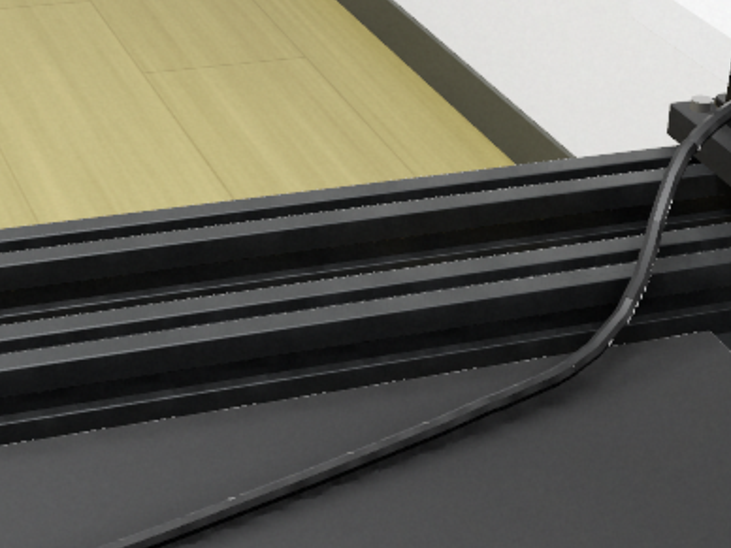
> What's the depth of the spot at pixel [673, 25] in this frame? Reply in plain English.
The distance from the camera to the spot at pixel [673, 25] is 105.9 cm.
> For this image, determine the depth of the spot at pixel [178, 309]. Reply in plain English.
The spot at pixel [178, 309] is at a depth of 68.1 cm.
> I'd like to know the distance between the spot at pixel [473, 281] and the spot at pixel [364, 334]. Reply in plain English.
The distance of the spot at pixel [473, 281] from the spot at pixel [364, 334] is about 5.2 cm.
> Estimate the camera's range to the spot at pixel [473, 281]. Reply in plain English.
As far as I can tell, the spot at pixel [473, 281] is 71.4 cm from the camera.
